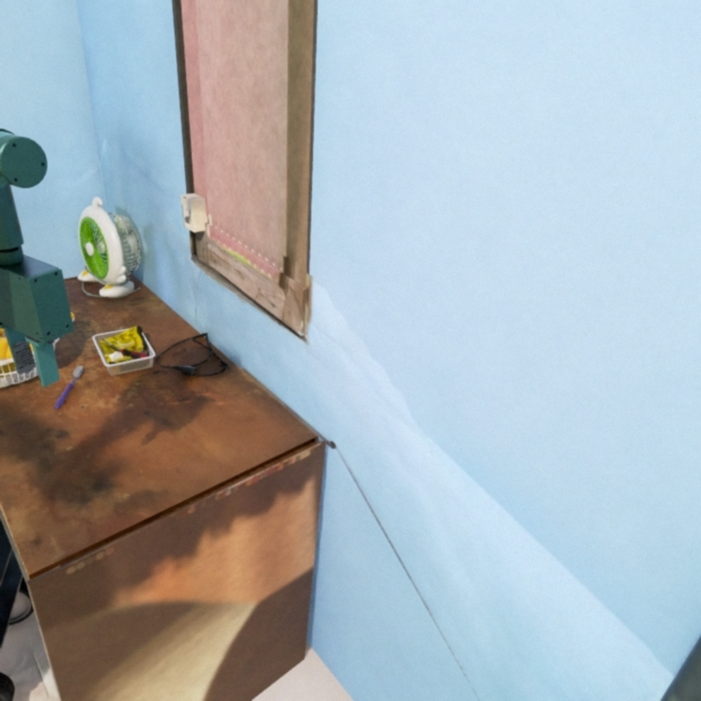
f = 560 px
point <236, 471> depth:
1.1 metres.
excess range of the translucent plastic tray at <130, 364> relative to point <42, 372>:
0.6 metres.
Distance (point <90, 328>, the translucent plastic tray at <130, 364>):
0.3 metres.
